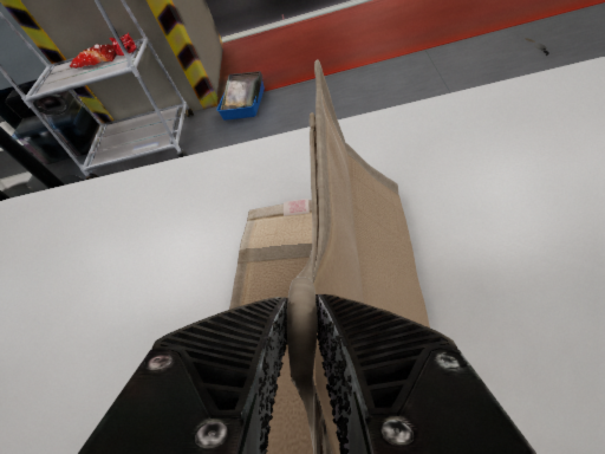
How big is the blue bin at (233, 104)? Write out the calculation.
True size: about 25.9 cm
Opposite edges: (237, 73), (242, 118)
Size in pixels = sqrt((242 - 237)^2 + (118 - 73)^2) = 45 px
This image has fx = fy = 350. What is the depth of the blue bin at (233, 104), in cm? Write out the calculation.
Depth = focal length * true size / size in pixels = 350 * 25.9 / 45 = 201.4 cm
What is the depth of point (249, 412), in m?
0.064
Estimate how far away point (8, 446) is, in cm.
29.3
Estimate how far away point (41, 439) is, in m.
0.290
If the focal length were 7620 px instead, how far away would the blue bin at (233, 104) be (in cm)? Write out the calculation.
Depth = focal length * true size / size in pixels = 7620 * 25.9 / 45 = 4385.7 cm
